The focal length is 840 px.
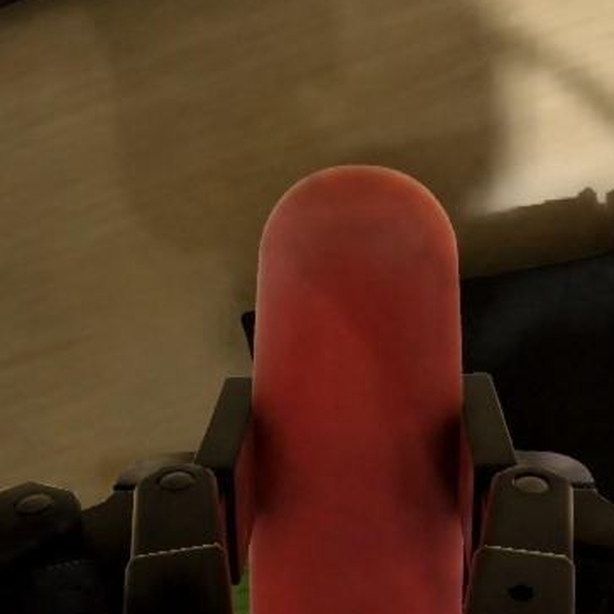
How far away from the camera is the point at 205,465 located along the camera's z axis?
13.3 cm

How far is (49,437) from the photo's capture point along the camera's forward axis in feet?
0.80

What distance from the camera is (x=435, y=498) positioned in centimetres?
15.2

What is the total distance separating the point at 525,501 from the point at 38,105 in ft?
0.52

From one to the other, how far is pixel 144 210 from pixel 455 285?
10.5 cm

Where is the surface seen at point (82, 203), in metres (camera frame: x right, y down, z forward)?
(-0.058, -0.027, 0.220)

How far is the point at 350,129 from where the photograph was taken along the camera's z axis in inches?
8.20

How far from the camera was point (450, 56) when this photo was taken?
0.659 ft

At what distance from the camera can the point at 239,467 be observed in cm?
13.7

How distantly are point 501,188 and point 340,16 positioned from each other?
59 millimetres

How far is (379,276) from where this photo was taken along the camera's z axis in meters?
0.14

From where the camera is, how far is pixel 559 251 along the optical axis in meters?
0.21

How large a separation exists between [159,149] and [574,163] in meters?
0.11

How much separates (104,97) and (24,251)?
0.05 metres

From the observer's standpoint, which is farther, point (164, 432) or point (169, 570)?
point (164, 432)

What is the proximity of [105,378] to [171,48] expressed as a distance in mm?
91

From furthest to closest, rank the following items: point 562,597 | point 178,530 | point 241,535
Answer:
point 241,535, point 178,530, point 562,597

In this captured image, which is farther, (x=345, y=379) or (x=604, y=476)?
(x=604, y=476)

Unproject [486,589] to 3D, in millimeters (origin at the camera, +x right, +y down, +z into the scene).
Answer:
(20, 31, 93)

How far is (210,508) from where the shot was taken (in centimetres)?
11.7

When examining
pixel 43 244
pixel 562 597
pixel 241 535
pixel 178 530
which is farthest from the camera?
pixel 43 244

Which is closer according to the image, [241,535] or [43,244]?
[241,535]

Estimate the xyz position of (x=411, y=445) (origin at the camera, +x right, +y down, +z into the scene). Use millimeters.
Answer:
(18, 24, 147)
